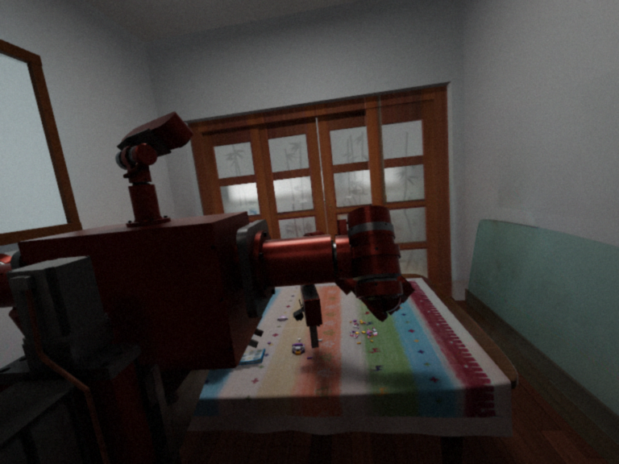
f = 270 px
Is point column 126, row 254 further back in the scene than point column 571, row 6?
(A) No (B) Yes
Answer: A
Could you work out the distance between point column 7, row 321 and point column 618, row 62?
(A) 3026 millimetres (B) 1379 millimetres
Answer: A
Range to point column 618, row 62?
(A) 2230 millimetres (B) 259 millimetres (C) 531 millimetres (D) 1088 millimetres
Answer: D
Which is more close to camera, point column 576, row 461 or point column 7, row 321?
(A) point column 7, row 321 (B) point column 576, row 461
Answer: B
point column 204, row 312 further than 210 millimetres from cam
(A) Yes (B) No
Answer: A
